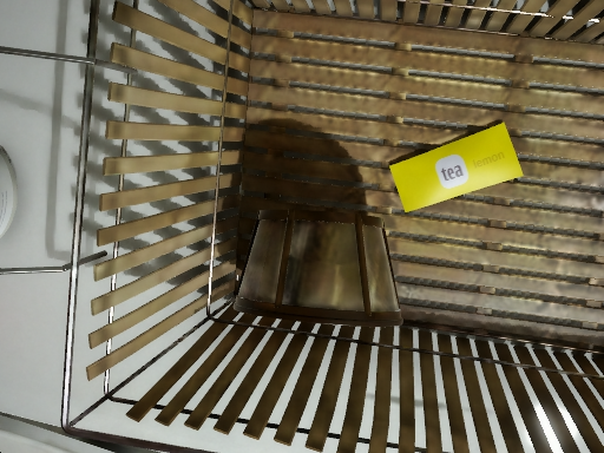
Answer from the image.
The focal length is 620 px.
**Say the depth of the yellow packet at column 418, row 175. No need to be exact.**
The yellow packet at column 418, row 175 sits 34 cm from the camera.

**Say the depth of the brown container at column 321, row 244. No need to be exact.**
The brown container at column 321, row 244 sits 29 cm from the camera.

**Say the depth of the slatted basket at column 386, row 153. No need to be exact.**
The slatted basket at column 386, row 153 sits 34 cm from the camera.

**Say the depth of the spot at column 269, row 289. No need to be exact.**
The spot at column 269, row 289 sits 29 cm from the camera.

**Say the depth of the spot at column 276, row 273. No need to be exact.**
The spot at column 276, row 273 sits 29 cm from the camera.

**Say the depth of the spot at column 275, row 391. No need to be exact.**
The spot at column 275, row 391 sits 31 cm from the camera.

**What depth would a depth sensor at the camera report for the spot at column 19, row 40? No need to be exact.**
The camera sees the spot at column 19, row 40 at a depth of 36 cm.

